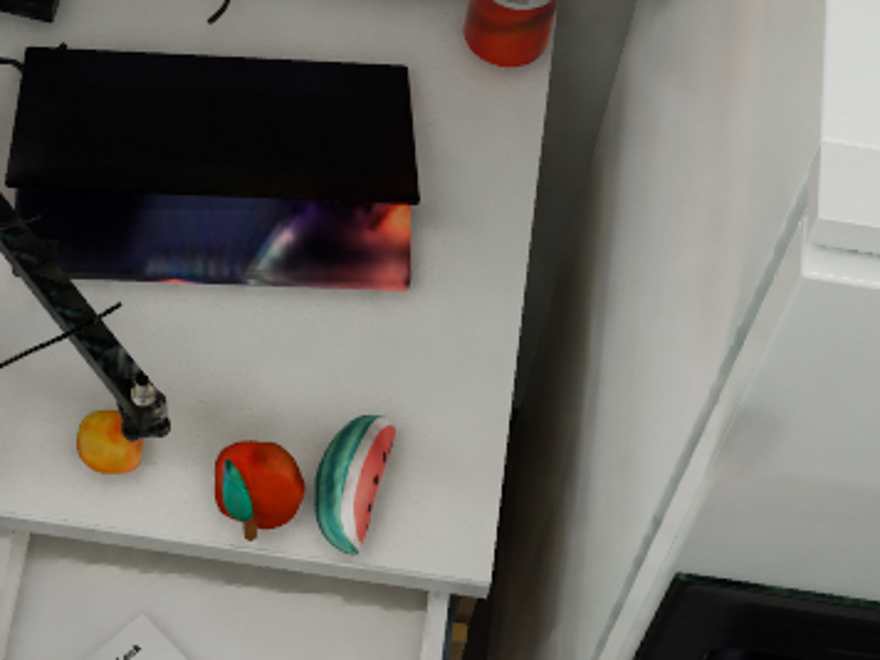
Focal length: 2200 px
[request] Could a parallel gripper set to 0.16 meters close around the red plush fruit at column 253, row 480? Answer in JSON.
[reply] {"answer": true}
